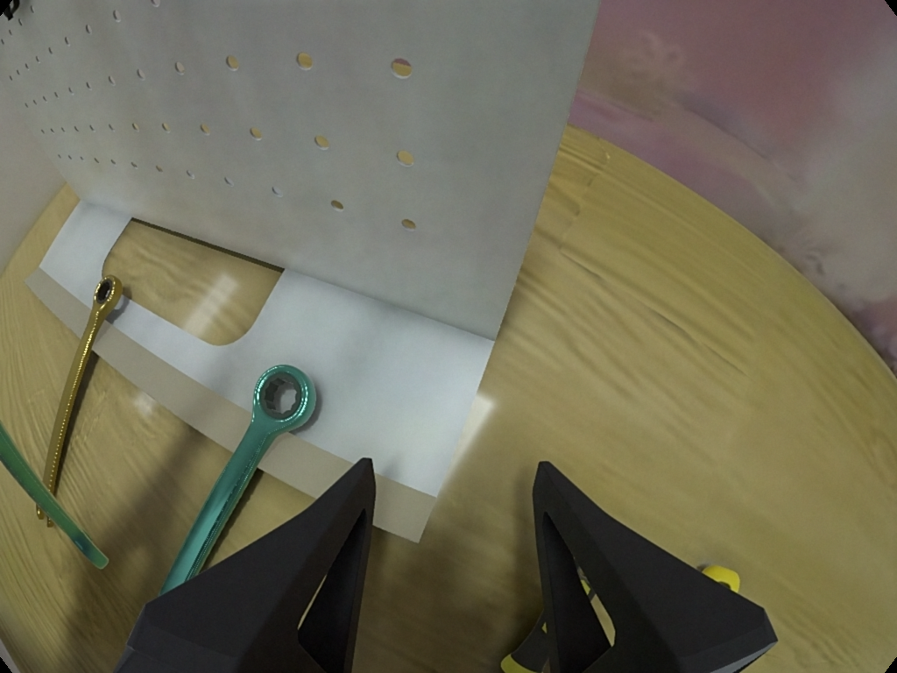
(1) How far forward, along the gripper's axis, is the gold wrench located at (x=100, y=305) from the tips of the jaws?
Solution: approx. 0.061 m
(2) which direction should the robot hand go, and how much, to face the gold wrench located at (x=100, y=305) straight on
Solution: left by 0.198 m; up by 0.035 m
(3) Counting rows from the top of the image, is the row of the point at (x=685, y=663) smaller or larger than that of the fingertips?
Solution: larger
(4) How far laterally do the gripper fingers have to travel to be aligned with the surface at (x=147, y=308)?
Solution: left by 0.170 m
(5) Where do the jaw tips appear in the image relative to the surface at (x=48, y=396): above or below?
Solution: below
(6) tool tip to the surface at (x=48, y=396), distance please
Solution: approx. 0.260 m
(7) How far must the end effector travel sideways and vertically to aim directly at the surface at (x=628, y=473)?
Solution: right by 0.073 m; down by 0.029 m
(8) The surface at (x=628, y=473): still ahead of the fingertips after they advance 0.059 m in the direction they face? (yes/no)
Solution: no
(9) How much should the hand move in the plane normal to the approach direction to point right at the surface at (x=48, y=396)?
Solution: left by 0.258 m; down by 0.014 m
